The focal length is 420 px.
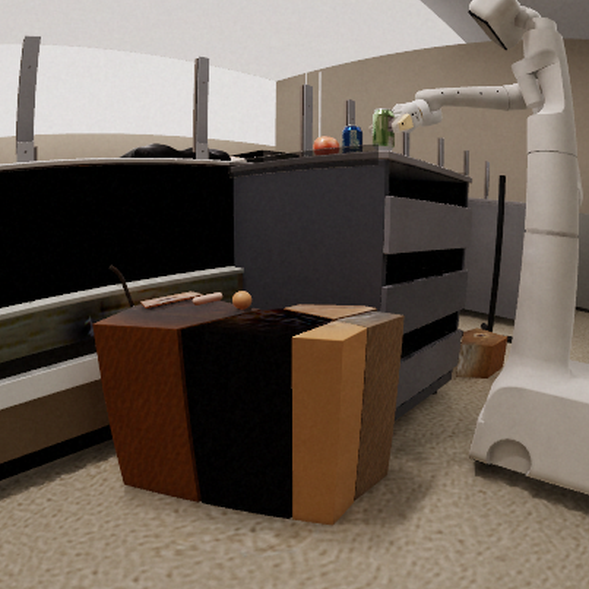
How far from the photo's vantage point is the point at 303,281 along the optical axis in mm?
1256

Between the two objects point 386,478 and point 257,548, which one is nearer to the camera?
point 257,548

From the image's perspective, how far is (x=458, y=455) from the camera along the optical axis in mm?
1135

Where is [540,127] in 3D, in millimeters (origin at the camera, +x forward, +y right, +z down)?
(894, 623, -454)

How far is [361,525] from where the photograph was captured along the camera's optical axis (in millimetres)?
857

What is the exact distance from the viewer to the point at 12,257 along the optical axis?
94.5 centimetres

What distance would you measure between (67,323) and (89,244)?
0.244 meters

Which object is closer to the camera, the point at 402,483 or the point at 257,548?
the point at 257,548

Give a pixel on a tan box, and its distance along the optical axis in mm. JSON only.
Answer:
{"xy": [331, 475], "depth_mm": 831}

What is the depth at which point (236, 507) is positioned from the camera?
2.988ft

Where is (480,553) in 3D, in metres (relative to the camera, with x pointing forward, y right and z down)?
(0.730, 0.418, 0.563)

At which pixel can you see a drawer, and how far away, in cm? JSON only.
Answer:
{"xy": [434, 219], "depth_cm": 120.6}

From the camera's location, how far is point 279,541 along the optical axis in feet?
2.652

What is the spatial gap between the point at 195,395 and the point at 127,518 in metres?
0.376

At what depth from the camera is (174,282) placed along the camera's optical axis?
1247 mm

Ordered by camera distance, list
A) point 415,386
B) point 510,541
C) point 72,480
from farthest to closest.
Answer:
point 415,386 > point 72,480 > point 510,541

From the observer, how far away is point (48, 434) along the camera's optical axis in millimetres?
983

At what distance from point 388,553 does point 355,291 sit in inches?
26.51

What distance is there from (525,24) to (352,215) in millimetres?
779
